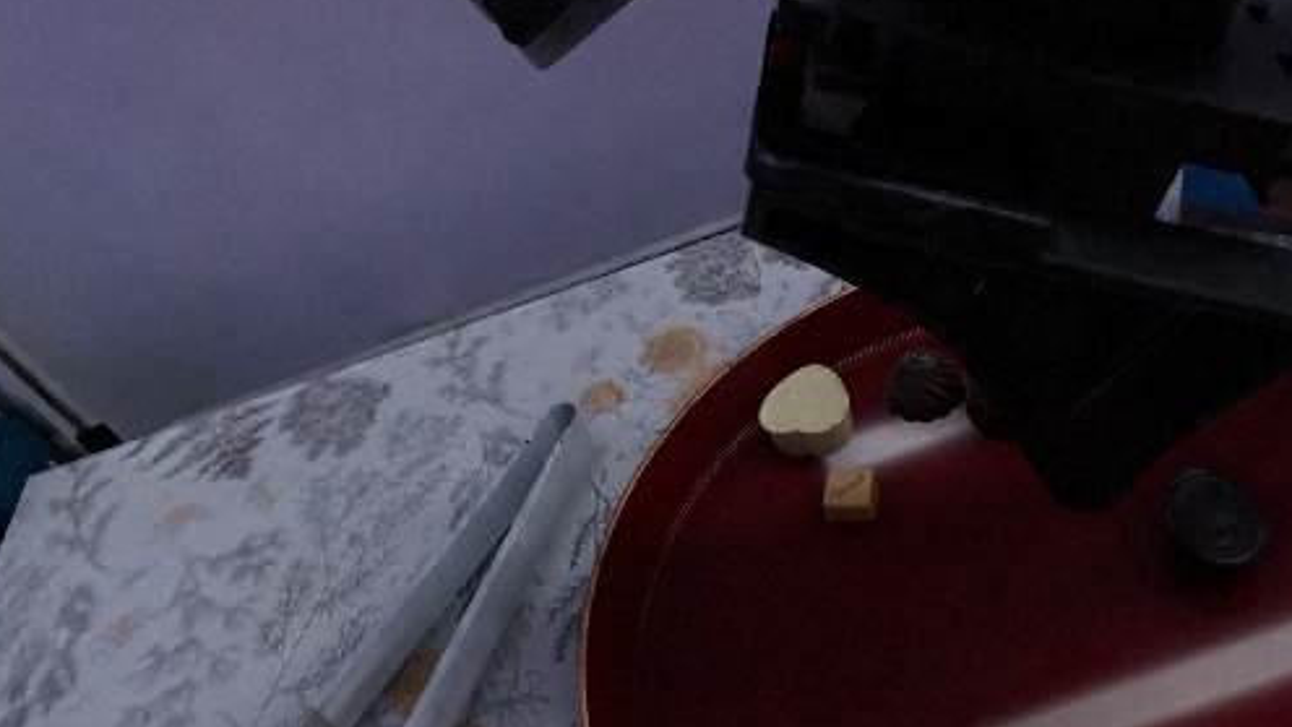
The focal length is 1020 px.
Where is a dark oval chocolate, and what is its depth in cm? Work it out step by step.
Pixel: (1220, 514)
Opposite edges: (1174, 480), (1257, 563)
Size in the image = √((1257 - 1174)² + (563 - 480)²) = 117 px
Actual size ≈ 3.6 cm
Distance from the camera = focal length × actual size / size in the image = 1020 × 3.6 / 117 = 31.4 cm
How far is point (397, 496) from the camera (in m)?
0.44
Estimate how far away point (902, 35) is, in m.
0.15
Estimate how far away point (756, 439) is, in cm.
40.1
